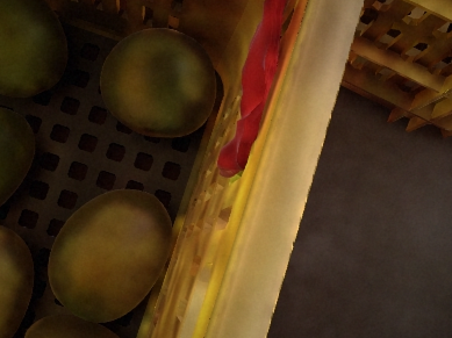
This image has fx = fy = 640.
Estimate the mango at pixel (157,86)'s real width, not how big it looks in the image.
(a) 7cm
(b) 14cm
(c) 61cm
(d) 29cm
(a)
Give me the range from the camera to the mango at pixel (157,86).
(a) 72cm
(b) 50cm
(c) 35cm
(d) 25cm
(c)
